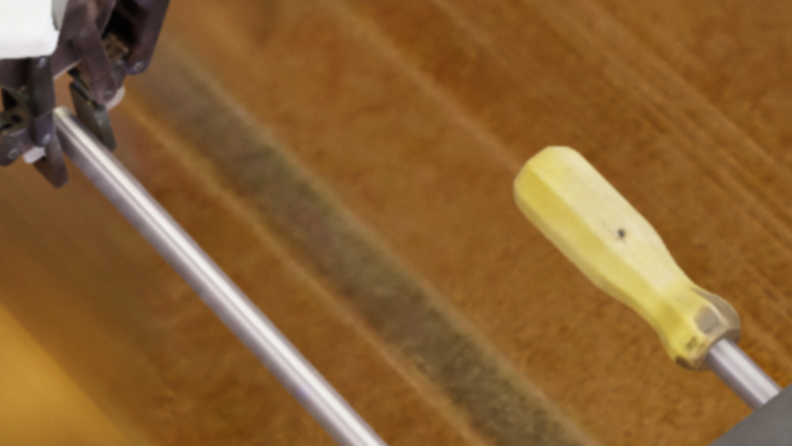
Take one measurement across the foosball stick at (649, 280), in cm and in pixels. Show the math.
Real span: about 3.0 cm
Endpoints: (625, 305), (672, 257)
Span in pixels = sqrt((672 - 625)^2 + (305 - 257)^2) = 67 px
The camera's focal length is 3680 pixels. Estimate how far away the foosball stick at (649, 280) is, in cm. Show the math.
Distance from the camera = focal length * real span / span in pixels = 3680 * 3.0 / 67 = 164.8 cm
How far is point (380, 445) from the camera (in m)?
1.623
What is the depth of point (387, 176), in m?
2.680
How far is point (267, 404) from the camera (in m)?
2.597
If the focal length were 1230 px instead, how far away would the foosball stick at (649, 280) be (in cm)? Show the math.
Distance from the camera = focal length * real span / span in pixels = 1230 * 3.0 / 67 = 55.1 cm
